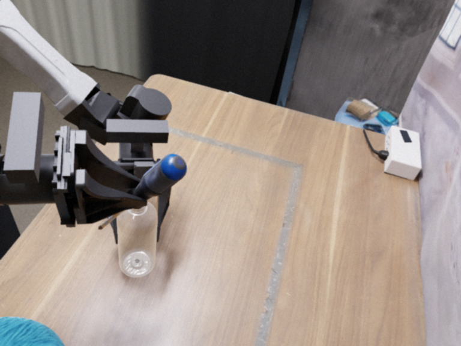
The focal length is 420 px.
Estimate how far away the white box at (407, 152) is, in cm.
99.8
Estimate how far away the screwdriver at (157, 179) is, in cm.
49.5
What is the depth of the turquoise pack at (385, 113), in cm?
219.3
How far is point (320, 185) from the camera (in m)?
0.95
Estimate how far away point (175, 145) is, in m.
0.99
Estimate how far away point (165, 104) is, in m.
0.68
